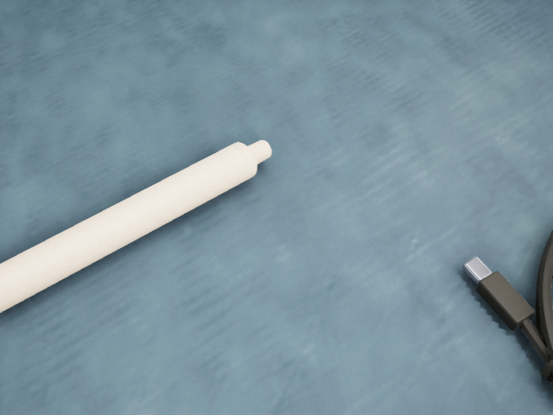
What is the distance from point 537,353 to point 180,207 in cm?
10.3

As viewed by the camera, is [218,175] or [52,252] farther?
[218,175]

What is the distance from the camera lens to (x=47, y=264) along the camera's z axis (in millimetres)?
266

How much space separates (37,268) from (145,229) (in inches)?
1.24

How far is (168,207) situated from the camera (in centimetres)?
28.3

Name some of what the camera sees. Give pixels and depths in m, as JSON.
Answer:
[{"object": "cream stick", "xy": [152, 200], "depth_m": 0.281}]

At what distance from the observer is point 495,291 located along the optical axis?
0.28m

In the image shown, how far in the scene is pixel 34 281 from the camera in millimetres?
265

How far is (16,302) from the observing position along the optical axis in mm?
265

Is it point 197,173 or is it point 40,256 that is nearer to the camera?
point 40,256

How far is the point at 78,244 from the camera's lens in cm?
27.0

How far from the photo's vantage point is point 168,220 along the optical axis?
0.28 metres

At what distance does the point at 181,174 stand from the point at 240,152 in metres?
0.02

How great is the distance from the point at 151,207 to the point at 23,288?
0.04 meters

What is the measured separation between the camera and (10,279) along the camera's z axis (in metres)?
0.26

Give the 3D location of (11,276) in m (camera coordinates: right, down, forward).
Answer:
(-0.066, 0.017, 0.262)

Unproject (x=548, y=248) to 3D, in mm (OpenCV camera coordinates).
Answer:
(76, 12, 293)
